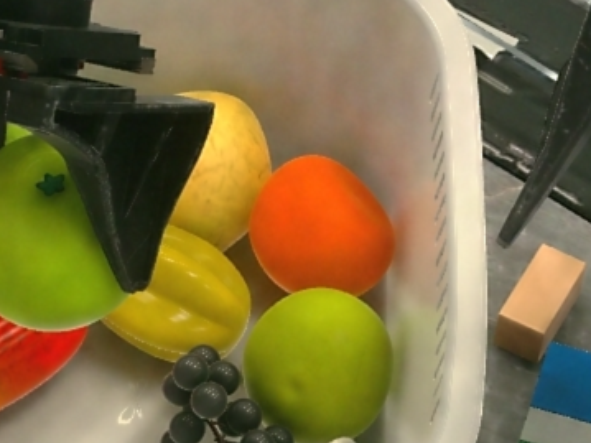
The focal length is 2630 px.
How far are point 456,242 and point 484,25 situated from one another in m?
0.308

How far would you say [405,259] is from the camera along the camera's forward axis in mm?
1214

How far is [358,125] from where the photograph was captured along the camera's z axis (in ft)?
4.210

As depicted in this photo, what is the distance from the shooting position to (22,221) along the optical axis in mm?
1014

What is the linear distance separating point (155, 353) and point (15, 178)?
0.238m

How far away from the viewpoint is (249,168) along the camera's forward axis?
125.3cm

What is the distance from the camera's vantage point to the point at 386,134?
49.82 inches

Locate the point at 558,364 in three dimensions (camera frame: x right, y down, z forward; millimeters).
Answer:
(123, 67, 1226)

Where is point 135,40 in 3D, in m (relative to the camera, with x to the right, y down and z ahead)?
(-0.061, -0.069, 1.014)

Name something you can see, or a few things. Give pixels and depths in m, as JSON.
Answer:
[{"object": "black grapes", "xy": [188, 377], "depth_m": 1.153}, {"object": "orange", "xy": [344, 247], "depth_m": 1.221}]

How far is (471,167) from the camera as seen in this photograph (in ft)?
3.751

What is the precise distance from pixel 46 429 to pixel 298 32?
0.732 feet

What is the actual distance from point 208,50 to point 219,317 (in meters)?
0.138

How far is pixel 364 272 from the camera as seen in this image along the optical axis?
1231 millimetres

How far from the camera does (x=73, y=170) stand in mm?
986
